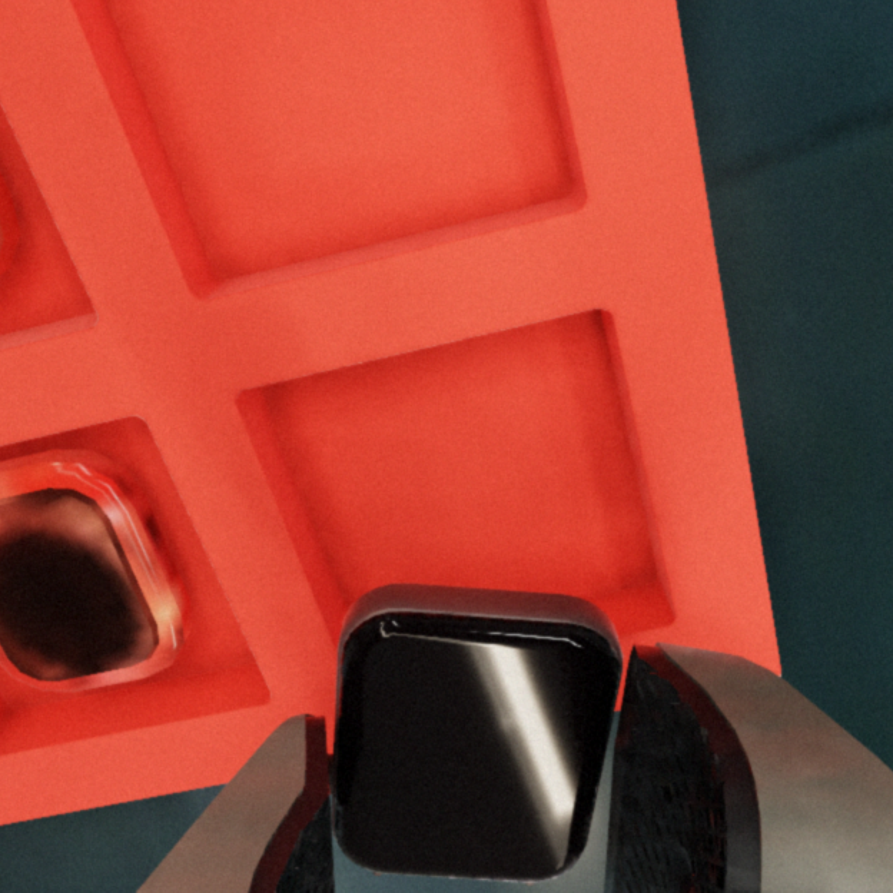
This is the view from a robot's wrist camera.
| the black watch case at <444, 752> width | 0.034 m |
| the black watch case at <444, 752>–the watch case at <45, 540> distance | 0.067 m |
